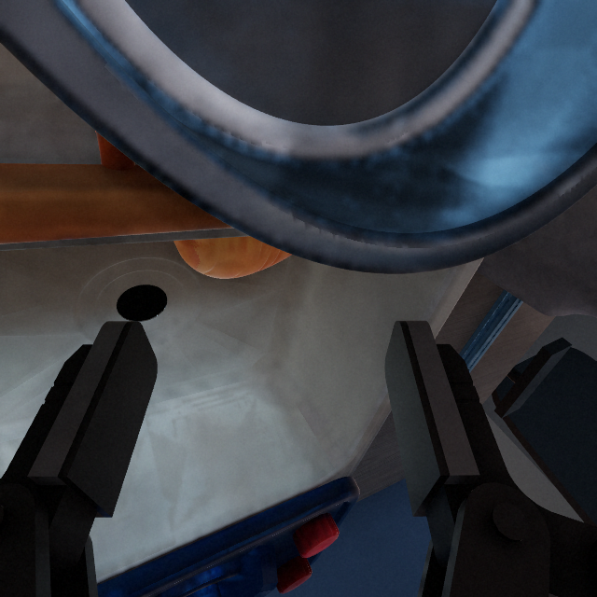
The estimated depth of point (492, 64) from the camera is 7 cm.
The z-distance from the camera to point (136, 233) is 5 cm.
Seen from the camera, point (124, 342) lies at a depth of 8 cm.
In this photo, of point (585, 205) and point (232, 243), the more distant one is point (585, 205).
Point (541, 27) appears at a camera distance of 7 cm.
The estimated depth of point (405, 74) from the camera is 6 cm.
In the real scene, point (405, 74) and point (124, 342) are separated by 8 cm, point to point.
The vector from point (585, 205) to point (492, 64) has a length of 13 cm.
